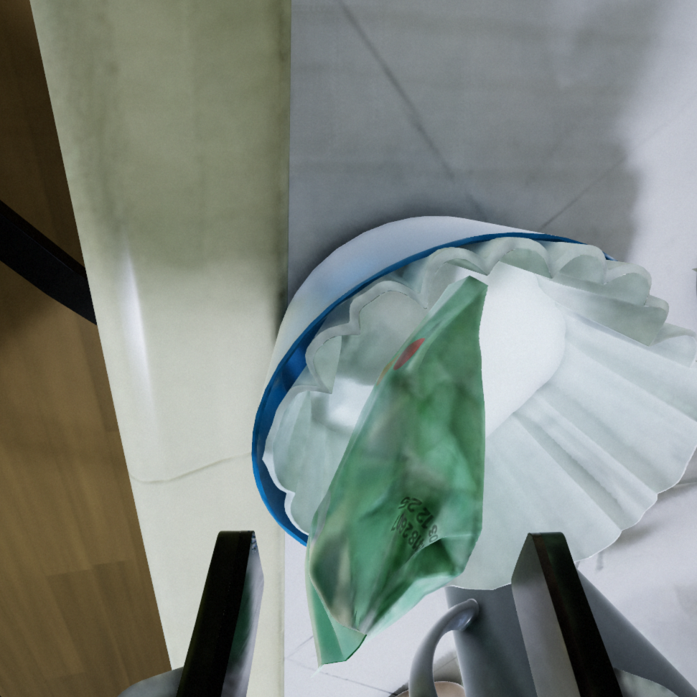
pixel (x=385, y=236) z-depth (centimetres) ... 13.8
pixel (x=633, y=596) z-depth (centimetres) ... 33.1
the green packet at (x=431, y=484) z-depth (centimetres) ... 9.9
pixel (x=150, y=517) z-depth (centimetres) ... 18.7
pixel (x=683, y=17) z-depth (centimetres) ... 14.6
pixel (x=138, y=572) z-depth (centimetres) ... 155.2
